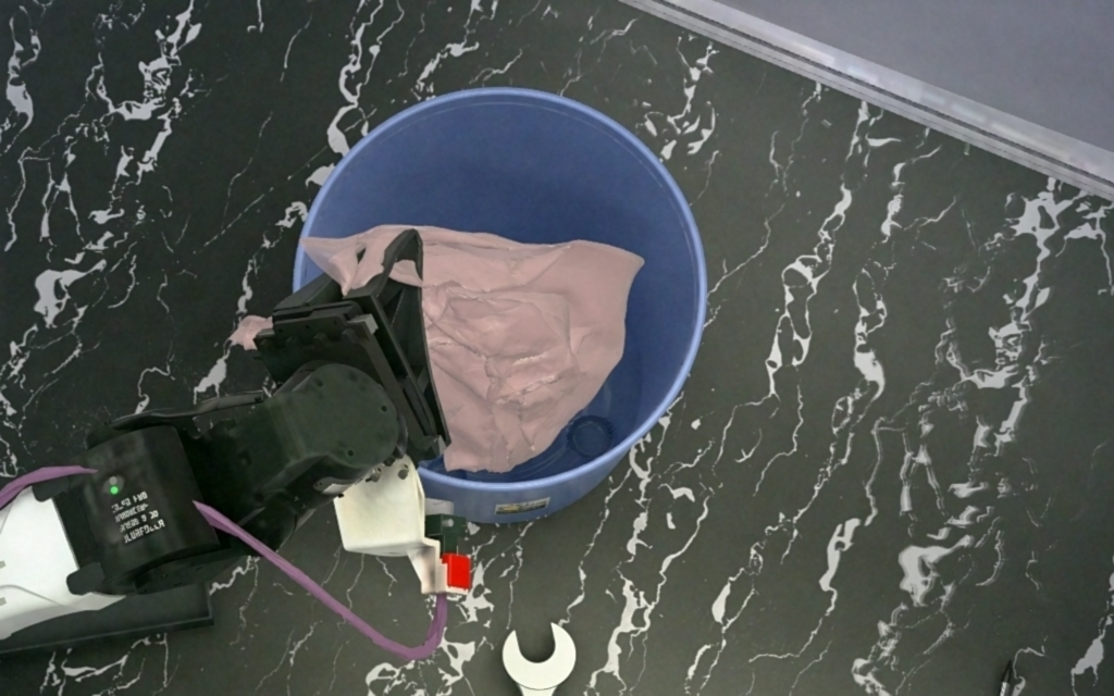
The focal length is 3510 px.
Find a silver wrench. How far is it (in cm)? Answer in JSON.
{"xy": [557, 668], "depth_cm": 226.5}
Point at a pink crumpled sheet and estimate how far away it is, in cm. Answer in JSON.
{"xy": [502, 351], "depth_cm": 198.8}
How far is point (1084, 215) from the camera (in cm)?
238.6
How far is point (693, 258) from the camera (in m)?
2.106
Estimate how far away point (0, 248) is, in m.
2.359
